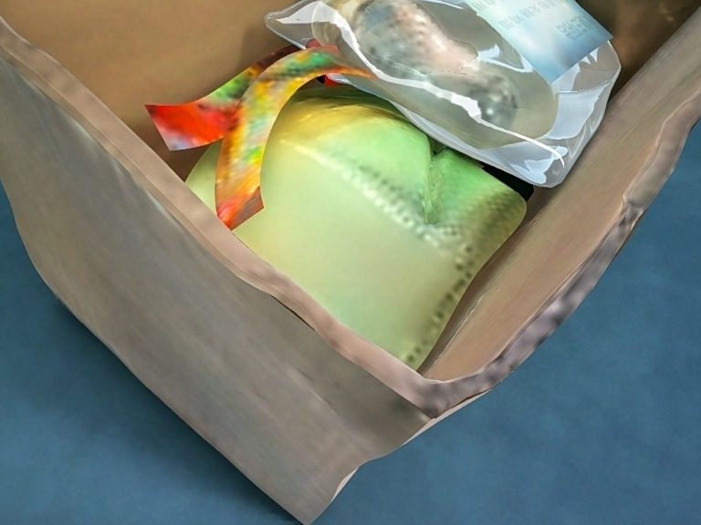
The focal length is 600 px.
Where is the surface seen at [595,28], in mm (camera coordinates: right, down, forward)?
(100, -96, 254)

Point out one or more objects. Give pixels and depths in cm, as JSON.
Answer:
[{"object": "orange red ribbon", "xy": [252, 101], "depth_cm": 19.2}]

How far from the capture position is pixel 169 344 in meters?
0.159

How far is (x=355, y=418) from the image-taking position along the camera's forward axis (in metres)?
0.096

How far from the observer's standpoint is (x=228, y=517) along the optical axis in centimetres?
20.7

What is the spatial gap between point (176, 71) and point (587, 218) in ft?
0.454

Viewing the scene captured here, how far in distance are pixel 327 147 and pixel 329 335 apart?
0.127 meters

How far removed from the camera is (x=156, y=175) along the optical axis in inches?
3.24

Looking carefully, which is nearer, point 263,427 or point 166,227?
point 166,227

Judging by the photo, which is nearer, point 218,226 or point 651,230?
point 218,226

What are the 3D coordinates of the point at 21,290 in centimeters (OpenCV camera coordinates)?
(-13.0, 1.1, 22.8)

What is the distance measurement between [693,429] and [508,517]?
0.099 m

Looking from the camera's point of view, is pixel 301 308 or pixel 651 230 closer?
pixel 301 308

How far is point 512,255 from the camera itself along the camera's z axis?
184 mm

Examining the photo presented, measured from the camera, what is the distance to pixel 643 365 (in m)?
0.280

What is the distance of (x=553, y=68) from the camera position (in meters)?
0.205

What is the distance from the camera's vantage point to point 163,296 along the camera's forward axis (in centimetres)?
13.3

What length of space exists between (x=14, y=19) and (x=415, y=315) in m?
0.126
